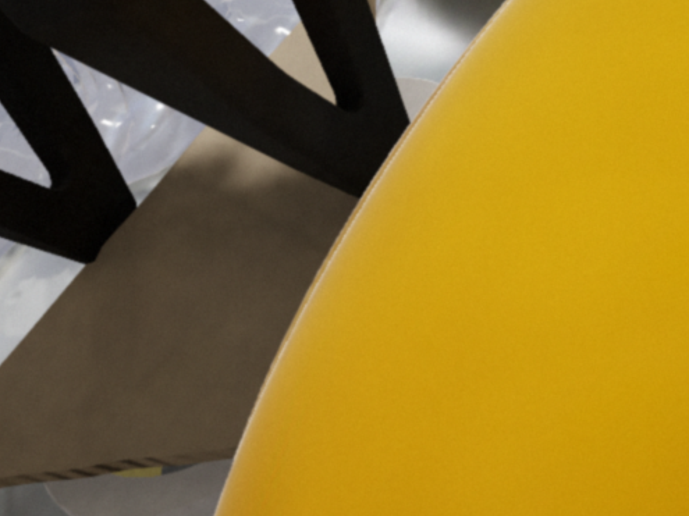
Could you estimate how far the point at 2,419 is from the camera? Tell me briefly.
Answer: It's roughly 432 millimeters from the lens.
What's the depth to the point at 453,486? Tell me briefly.
Answer: It's roughly 275 millimeters from the lens.
Not the pixel distance, the real one: how far is the point at 453,486 from the point at 664,244? Tell me briefly.
Answer: My estimate is 34 millimeters.
At what distance from the camera does the point at 447,466 appear? Tell me briefly.
Answer: 277 millimeters.
